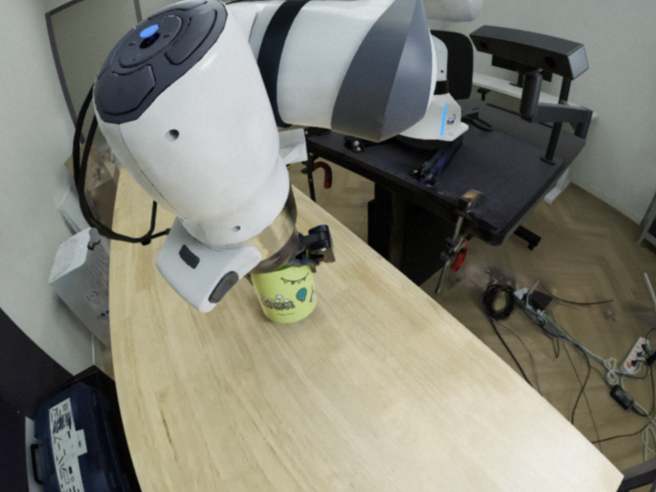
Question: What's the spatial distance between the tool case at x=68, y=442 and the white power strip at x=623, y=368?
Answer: 80.6 inches

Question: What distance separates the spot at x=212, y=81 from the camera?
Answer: 3.6 inches

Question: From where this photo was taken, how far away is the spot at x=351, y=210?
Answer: 72.9 inches

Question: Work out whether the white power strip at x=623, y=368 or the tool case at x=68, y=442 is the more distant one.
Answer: The white power strip

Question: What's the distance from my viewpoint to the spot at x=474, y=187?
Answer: 21.6 inches

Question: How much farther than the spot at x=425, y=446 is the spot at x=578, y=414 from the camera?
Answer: 17.4 inches

